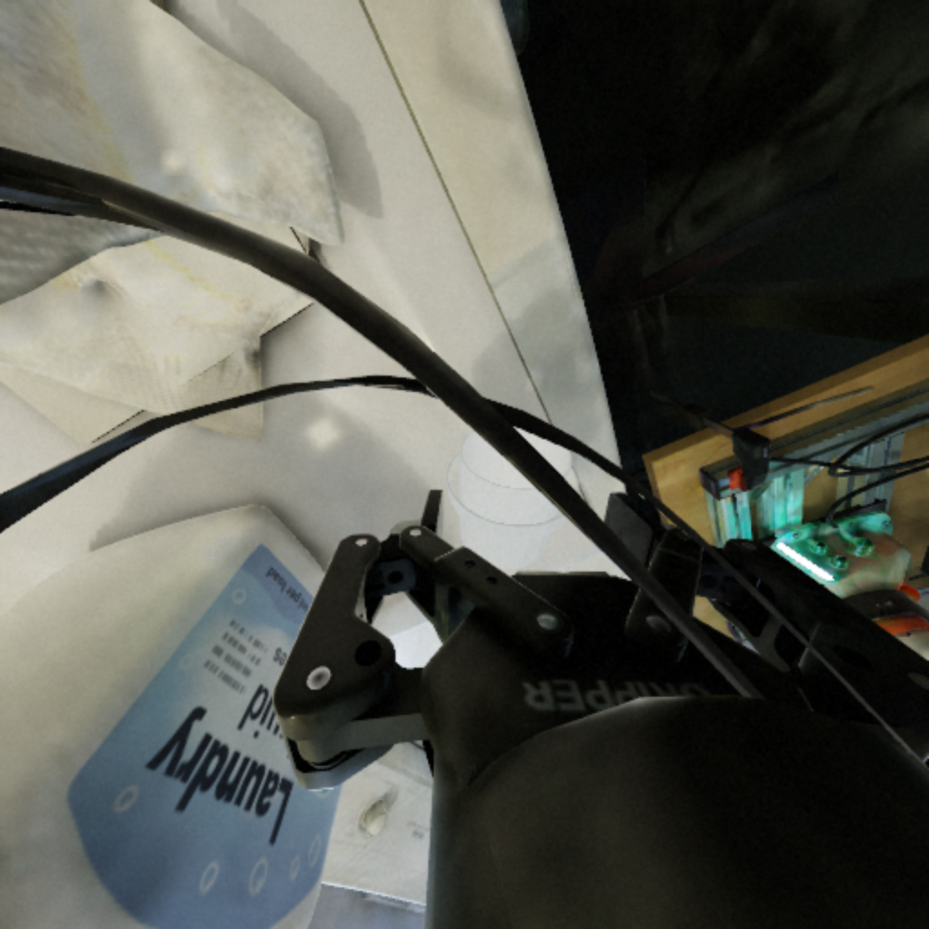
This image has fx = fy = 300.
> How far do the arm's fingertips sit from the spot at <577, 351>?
Roughly 90 mm.
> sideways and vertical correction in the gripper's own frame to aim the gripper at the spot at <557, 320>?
Right: 20 mm, up: 93 mm.
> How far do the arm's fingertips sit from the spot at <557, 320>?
Roughly 99 mm.
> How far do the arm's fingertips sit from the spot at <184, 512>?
Roughly 239 mm.
